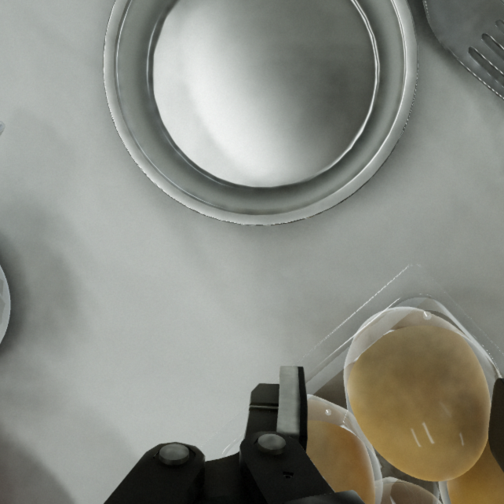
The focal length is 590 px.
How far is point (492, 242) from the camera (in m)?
0.22
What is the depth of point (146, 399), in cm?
23.8
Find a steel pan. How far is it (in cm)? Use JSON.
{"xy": [235, 111], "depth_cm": 21.5}
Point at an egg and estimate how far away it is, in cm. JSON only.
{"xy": [410, 370], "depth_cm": 17.1}
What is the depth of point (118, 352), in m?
0.24
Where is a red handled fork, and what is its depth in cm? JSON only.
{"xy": [463, 16], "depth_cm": 20.3}
